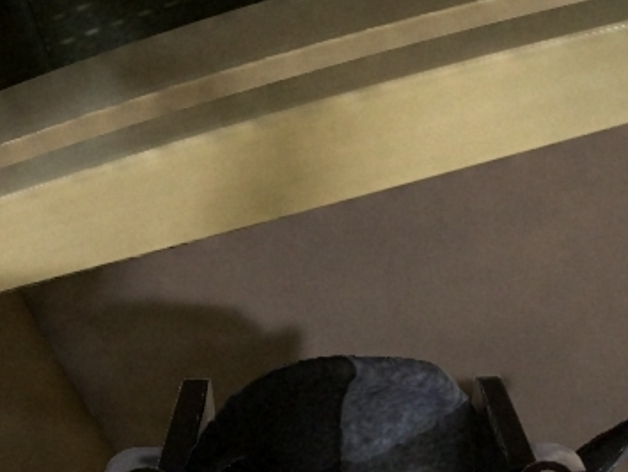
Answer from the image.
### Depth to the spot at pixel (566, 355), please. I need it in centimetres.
About 28.2 cm.

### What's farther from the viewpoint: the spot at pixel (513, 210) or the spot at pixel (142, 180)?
The spot at pixel (513, 210).

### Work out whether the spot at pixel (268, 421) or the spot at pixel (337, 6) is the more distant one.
The spot at pixel (337, 6).

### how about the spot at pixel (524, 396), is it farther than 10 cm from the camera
Yes.

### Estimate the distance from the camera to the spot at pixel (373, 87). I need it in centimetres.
About 10.8 cm.

